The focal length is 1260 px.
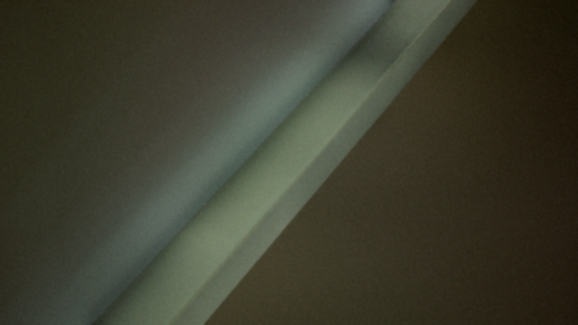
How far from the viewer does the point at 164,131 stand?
1.106ft

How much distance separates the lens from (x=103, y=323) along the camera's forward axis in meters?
0.337

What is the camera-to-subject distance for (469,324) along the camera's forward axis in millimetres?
362

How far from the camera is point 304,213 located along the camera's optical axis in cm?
39.5

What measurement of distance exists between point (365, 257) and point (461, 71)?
4.07 inches

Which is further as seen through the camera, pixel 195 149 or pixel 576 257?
pixel 576 257

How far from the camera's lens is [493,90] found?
446mm

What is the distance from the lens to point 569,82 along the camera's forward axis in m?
0.451

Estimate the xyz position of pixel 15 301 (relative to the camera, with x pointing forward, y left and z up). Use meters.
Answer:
(0.300, 0.065, -0.033)

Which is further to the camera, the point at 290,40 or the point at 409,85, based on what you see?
the point at 409,85

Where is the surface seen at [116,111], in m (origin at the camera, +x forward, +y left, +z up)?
(0.311, 0.042, 0.013)

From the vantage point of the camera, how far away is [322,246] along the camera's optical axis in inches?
15.11

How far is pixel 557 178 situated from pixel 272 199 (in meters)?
0.099

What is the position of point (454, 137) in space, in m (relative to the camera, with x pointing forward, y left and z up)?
(0.426, -0.056, 0.009)

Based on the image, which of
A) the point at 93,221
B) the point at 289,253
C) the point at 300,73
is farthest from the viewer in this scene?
the point at 300,73

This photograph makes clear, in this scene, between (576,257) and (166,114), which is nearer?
(166,114)

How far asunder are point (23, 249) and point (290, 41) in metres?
0.129

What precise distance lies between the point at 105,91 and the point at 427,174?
14.2cm

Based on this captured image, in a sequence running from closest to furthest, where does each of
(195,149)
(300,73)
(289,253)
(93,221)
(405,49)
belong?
1. (93,221)
2. (195,149)
3. (289,253)
4. (300,73)
5. (405,49)

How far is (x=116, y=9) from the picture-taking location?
294 mm

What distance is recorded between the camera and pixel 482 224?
1.293 ft

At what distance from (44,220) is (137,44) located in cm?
4.8

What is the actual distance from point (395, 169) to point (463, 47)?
2.98 inches
